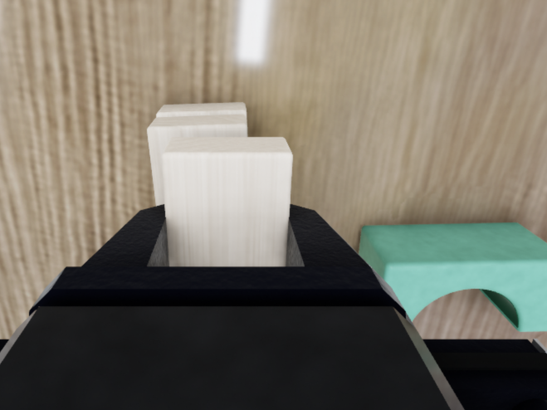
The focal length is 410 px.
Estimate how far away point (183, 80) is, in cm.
13.4
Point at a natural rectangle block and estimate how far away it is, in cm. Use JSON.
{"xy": [174, 111], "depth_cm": 12.5}
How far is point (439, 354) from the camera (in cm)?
6.3
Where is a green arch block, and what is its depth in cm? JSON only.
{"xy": [460, 252], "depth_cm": 13.4}
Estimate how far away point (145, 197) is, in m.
0.150
